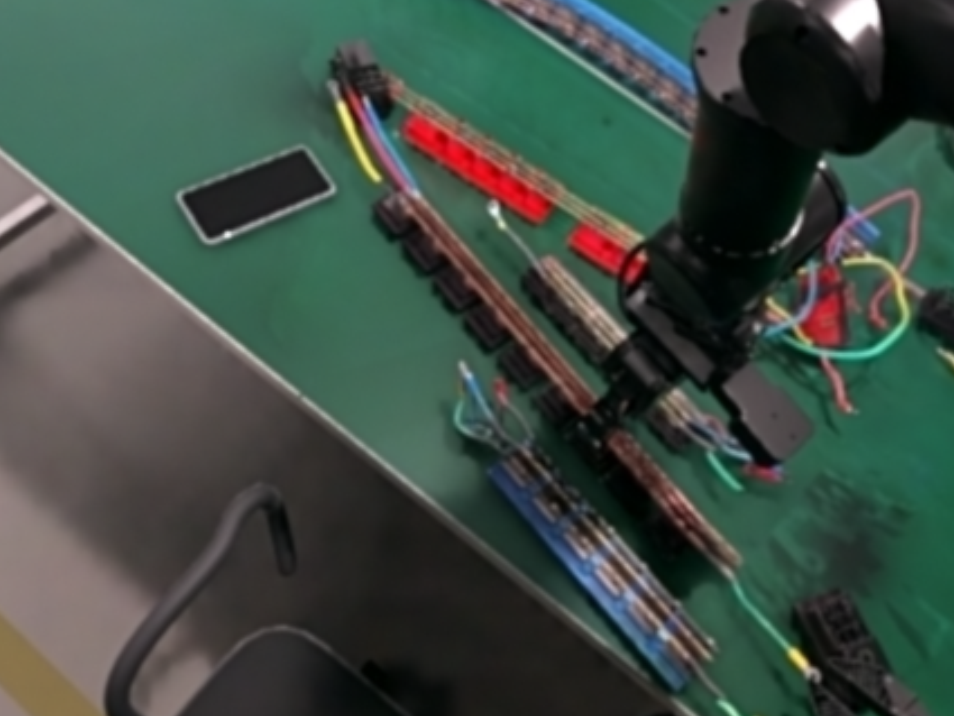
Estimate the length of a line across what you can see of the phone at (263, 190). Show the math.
Real size ≈ 15.1 cm
Endpoints: (190, 222), (320, 167)
Size in pixels = √((320 - 190)² + (222 - 167)²) = 141 px
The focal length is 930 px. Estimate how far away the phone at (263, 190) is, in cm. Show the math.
Distance = focal length · real size / size in pixels = 930 · 15.1 / 141 = 99.6 cm
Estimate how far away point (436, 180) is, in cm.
107.5
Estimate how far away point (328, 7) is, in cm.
119.1
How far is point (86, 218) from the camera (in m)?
0.947
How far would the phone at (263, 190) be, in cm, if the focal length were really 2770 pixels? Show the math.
Distance = focal length · real size / size in pixels = 2770 · 15.1 / 141 = 296.6 cm
